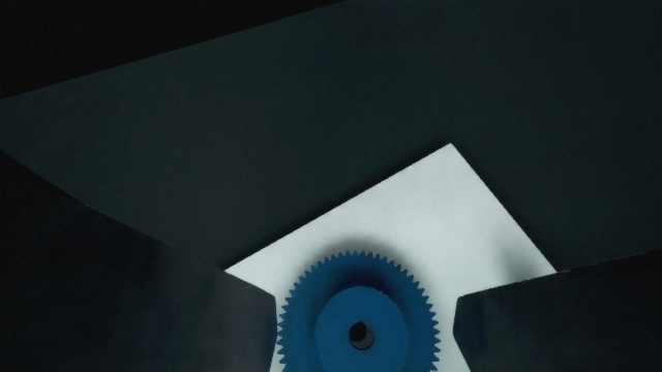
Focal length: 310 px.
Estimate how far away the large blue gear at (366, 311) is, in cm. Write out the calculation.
Real size ≈ 5.6 cm
Endpoints: (284, 311), (429, 311)
Size in pixels = 429 - 284 = 145 px
Distance = focal length × real size / size in pixels = 310 × 5.6 / 145 = 12.0 cm
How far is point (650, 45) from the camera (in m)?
0.194
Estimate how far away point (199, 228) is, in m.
0.149
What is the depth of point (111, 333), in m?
0.023
